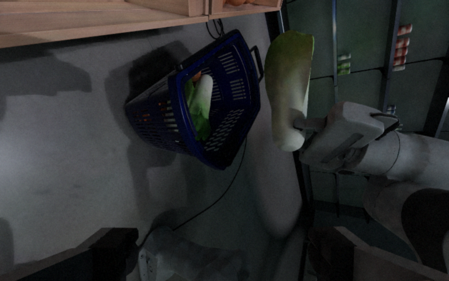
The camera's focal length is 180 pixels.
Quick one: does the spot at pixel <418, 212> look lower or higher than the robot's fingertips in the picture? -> higher
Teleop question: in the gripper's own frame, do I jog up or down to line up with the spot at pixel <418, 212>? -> down
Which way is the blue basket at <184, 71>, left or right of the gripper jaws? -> left
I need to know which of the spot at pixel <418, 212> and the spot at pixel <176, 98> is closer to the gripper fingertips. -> spot at pixel <418, 212>
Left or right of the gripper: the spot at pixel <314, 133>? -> right
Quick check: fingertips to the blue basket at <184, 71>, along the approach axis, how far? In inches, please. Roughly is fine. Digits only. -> 14
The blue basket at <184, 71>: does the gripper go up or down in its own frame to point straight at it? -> up
